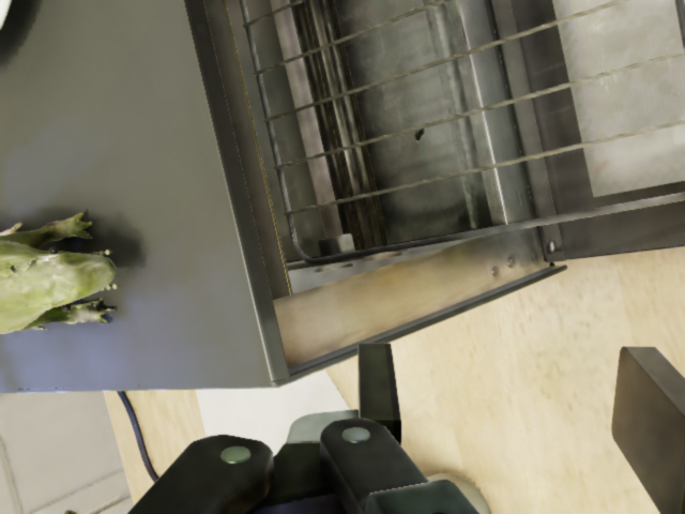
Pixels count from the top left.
Aligning the TCP with the spot at (628, 512) requires a shift to the right.
Laterally, the wire rack located at (409, 245) lies away from the gripper tips by 0.8 cm left.
Seen from the wrist camera, the green dinosaur toy located at (45, 274) is offset from the fingertips by 13.4 cm left.
The remaining forward travel before the fingers are even with the green dinosaur toy located at (45, 274) is 8.6 cm.
The side offset from the fingertips to the spot at (179, 11) works out to 8.9 cm left.
The gap between the jaw tips and the spot at (321, 8) is about 30.5 cm.
